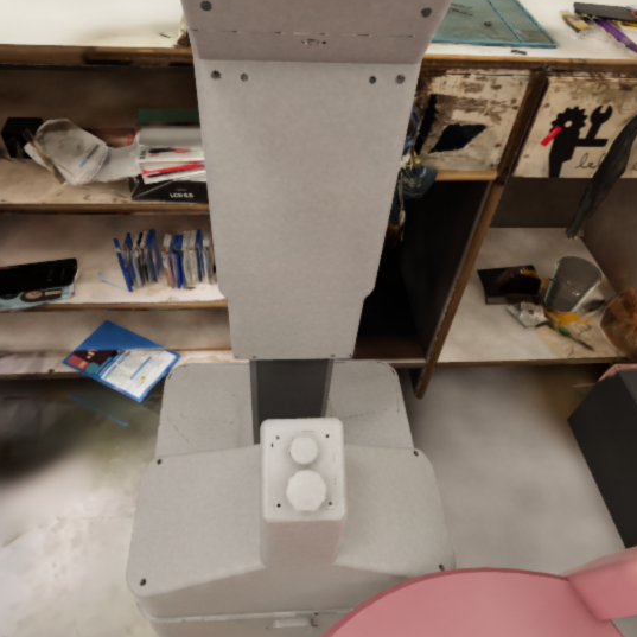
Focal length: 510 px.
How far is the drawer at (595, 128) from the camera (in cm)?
85.0
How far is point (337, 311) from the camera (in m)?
0.628
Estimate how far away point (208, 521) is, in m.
0.710
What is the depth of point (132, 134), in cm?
93.7
